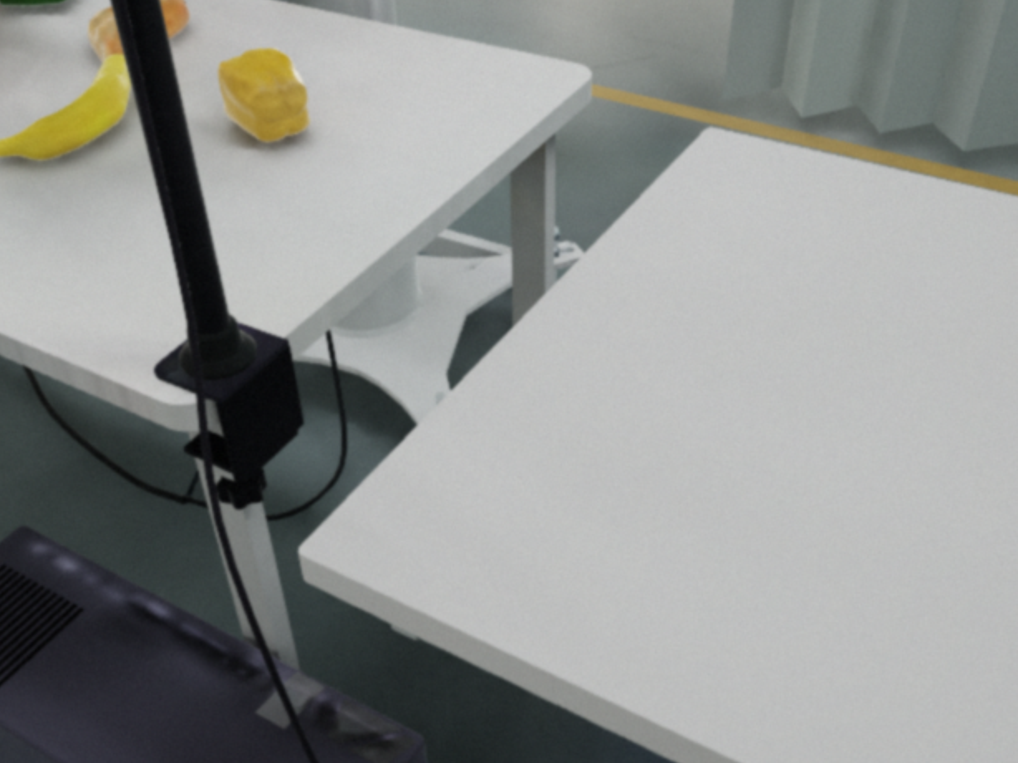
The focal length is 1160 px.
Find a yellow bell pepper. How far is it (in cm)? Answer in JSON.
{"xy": [259, 85], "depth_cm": 102.8}
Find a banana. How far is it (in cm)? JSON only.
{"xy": [37, 141], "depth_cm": 104.3}
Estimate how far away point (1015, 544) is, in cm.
65.9
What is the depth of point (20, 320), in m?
0.88
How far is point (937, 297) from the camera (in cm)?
83.7
